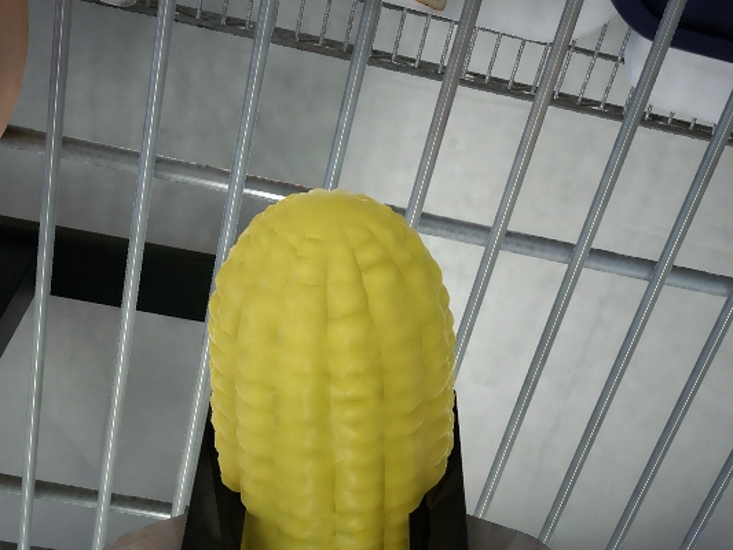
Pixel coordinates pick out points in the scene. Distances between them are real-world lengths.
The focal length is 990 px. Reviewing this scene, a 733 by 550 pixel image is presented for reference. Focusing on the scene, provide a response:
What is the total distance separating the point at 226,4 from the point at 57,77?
0.61 m

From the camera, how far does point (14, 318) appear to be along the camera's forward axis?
891 millimetres

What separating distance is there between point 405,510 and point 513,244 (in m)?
0.11

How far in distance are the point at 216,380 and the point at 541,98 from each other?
11.5cm

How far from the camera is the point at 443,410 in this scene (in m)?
0.12

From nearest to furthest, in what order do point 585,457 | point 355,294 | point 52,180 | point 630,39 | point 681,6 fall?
point 355,294 → point 681,6 → point 52,180 → point 585,457 → point 630,39

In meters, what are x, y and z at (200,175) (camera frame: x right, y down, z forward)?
(-0.037, -0.022, 0.221)

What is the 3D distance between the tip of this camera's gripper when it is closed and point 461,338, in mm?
90

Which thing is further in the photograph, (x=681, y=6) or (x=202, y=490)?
(x=681, y=6)

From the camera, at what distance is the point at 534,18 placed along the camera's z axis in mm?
612

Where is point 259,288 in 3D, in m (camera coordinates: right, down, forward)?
(-0.012, 0.001, 0.112)

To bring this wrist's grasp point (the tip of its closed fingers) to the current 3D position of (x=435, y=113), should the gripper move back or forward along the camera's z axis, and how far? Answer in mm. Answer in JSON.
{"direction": "forward", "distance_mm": 56}

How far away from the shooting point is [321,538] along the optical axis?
0.12 meters

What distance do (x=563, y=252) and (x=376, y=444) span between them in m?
0.12

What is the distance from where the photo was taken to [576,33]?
61.8cm

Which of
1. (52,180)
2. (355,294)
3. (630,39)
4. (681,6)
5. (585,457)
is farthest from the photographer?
(630,39)

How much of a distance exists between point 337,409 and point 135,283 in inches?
5.09

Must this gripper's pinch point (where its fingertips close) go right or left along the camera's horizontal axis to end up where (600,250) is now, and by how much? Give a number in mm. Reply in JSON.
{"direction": "right", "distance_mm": 60}

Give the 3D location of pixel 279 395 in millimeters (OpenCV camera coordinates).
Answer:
(-10, 14, 114)

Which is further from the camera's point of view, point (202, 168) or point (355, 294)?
point (202, 168)

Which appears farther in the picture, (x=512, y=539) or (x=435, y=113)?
(x=435, y=113)

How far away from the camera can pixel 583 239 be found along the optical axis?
0.738ft

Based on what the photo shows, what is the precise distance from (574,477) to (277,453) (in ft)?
0.53

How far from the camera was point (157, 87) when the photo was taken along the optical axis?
8.16 inches

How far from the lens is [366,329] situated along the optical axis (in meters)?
0.11

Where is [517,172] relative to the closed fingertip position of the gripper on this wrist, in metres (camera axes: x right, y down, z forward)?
(0.038, -0.048, 0.062)

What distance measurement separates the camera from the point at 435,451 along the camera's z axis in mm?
126
